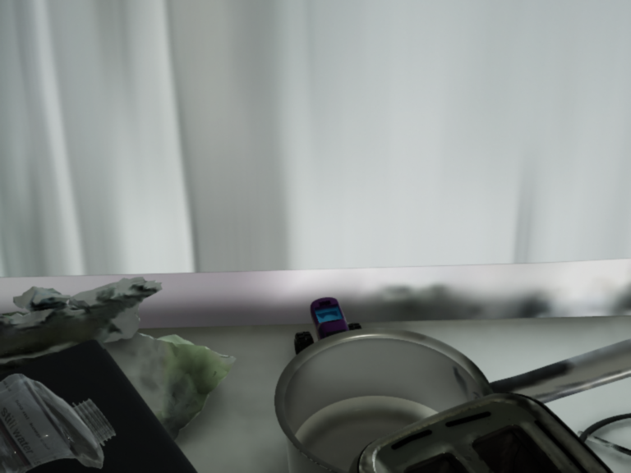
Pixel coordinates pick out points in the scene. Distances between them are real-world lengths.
The Euclidean distance from the spot at pixel (607, 424) to the spot at pixel (107, 389) measures forty-four centimetres.
Looking through the camera, the spot at pixel (581, 318) is about one hundred forty-four centimetres away.
From the lens, the spot at pixel (521, 366) is about one hundred thirty-nine centimetres away.
The spot at pixel (207, 458) and the spot at pixel (107, 389) differ in depth, and the closer of them is the spot at pixel (107, 389).
The distance between the camera and the spot at pixel (373, 362) comes out to one hundred thirty-two centimetres.
Straight-line distance, the spot at pixel (545, 323) to the spot at pixel (521, 366): five centimetres.
By my estimate, the spot at pixel (545, 323) is one hundred forty-three centimetres from the camera.
